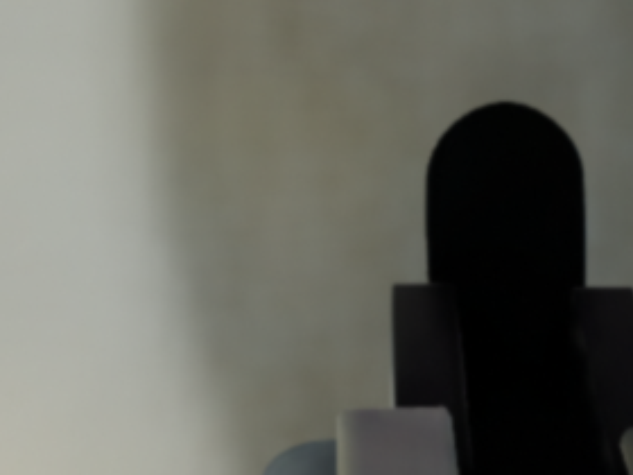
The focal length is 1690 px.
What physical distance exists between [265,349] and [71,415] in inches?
1.13

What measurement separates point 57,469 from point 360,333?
46 millimetres

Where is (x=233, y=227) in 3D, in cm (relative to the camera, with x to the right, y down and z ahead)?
(-1.2, -0.2, 25.1)

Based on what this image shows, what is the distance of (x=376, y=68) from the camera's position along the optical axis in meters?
0.261

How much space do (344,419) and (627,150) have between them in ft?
0.414

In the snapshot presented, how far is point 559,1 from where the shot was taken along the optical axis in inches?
10.43

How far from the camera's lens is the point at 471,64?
0.856 feet

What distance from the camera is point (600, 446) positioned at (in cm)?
16.0

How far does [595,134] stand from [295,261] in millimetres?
50

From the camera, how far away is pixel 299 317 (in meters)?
0.246

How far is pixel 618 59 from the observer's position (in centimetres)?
26.1

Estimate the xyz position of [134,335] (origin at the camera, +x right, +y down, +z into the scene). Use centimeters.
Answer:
(-2.6, 1.4, 24.5)

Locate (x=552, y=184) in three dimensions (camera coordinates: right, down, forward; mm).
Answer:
(27, -6, 190)

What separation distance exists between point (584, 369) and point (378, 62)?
0.100m

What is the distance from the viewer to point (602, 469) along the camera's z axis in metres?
0.159

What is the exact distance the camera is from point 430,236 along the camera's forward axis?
189mm

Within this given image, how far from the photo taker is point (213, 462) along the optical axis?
23.8 cm
